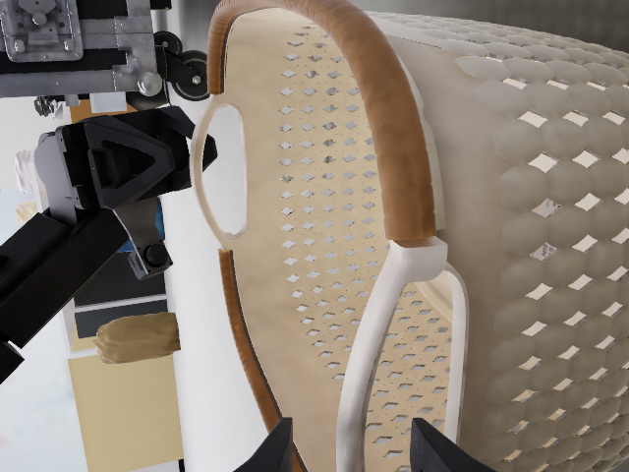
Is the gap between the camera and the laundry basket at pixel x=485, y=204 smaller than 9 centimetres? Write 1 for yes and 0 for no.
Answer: 0
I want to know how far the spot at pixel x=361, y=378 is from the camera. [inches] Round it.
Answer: Depth: 6 inches.
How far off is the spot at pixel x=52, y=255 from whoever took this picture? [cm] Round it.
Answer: 49 centimetres, roughly.
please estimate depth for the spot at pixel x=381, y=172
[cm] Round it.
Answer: I'd say 14 centimetres.
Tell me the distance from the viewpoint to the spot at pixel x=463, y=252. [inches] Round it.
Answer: Estimated at 6 inches.
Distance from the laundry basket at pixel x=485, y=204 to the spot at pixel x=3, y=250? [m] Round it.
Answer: Straight line: 0.48 metres.
